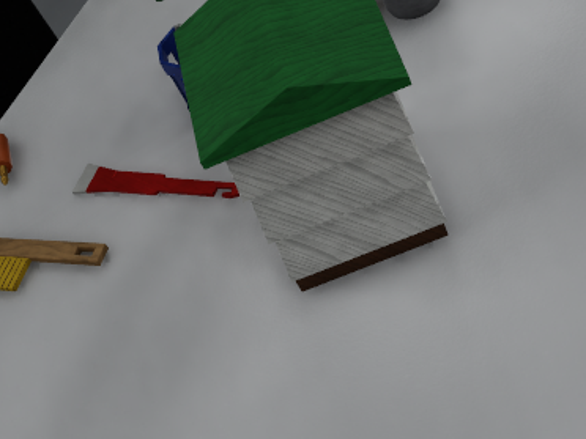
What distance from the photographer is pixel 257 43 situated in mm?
527

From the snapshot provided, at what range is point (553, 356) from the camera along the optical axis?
1.777 feet

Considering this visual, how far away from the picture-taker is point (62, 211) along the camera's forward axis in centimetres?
74.5

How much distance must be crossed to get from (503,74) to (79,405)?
35.0cm

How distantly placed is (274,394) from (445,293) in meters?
0.115

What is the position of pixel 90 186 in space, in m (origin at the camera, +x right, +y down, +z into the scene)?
(-0.149, -0.024, 0.746)

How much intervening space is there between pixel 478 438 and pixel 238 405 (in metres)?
0.143

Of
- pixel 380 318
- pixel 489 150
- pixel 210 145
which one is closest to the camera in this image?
pixel 210 145

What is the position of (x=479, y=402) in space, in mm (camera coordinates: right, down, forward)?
(100, 98, 540)

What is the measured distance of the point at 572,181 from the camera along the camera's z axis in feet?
1.990

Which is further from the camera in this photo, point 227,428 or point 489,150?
point 489,150

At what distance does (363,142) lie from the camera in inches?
21.24

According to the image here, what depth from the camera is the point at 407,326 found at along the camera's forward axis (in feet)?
1.916

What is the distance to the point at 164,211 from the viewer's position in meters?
0.709

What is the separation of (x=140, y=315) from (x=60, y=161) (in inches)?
7.17

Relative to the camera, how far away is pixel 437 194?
0.636 metres

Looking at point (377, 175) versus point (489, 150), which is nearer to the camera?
point (377, 175)

